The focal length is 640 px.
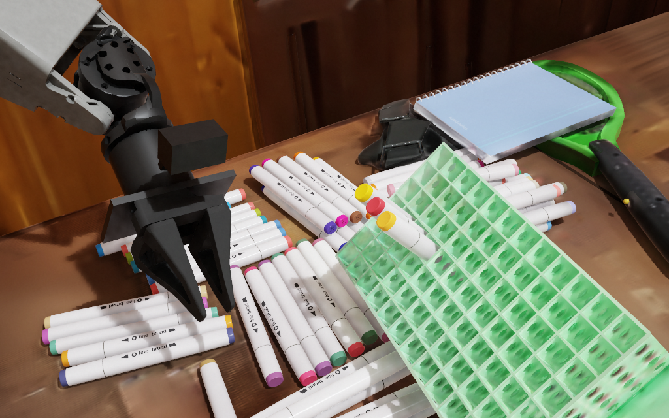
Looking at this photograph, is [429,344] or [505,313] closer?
[505,313]

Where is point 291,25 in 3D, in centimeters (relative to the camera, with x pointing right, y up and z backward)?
(-6.6, 27.9, -97.1)

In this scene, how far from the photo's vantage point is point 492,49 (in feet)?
3.898

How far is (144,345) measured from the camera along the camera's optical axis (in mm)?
571

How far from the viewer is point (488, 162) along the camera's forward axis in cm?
75.6

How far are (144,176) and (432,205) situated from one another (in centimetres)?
23.0

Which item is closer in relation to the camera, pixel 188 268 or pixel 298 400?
pixel 188 268

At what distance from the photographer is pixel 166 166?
440 millimetres

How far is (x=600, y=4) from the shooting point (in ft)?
4.084

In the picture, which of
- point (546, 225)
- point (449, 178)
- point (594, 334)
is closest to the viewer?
point (594, 334)

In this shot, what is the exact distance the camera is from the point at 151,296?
613mm

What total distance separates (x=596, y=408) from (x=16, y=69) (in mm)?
482

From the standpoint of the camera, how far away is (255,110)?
104.7 centimetres

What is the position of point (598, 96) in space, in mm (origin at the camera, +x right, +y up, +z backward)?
(372, 158, -896)

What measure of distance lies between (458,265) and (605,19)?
100.9 cm

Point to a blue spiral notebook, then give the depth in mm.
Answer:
(498,132), 793 mm

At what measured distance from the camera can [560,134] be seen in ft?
2.609

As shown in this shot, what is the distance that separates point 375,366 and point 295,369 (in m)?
0.070
